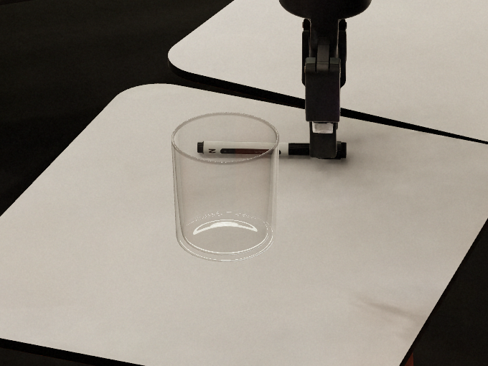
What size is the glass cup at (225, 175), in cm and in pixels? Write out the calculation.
Actual size ≈ 11.8 cm
Edge pixels: (225, 111), (225, 261)
Apparent size = 261 - 111 = 150 px
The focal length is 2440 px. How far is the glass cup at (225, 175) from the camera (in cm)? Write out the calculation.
Depth = focal length * actual size / apparent size = 2440 * 11.8 / 150 = 191.9 cm
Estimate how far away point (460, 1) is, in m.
2.265
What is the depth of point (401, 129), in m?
2.039
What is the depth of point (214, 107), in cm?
207.7
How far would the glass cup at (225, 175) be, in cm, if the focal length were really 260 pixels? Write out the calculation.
Depth = focal length * actual size / apparent size = 260 * 11.8 / 150 = 20.5 cm
